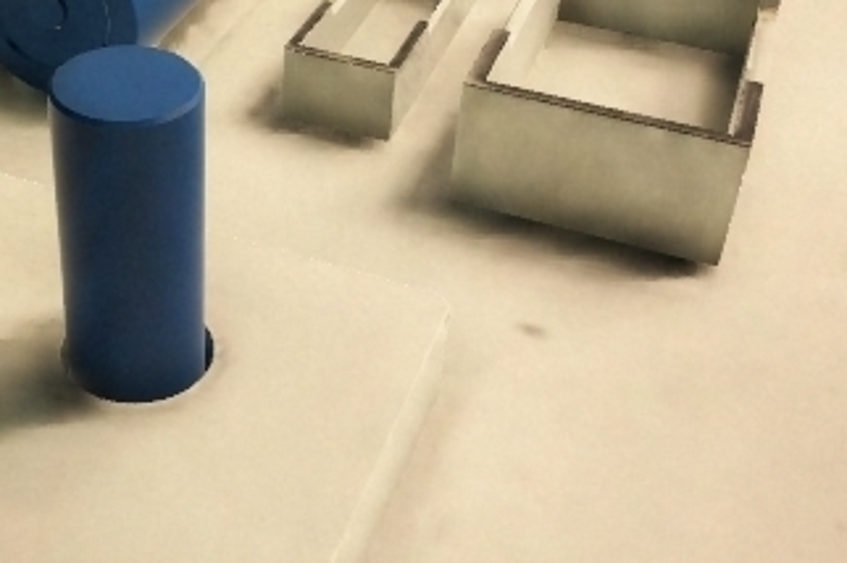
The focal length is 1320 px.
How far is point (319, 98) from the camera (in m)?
0.213
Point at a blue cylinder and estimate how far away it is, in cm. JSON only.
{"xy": [151, 111], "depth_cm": 12.6}
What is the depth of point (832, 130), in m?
0.217
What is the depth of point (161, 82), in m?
0.130
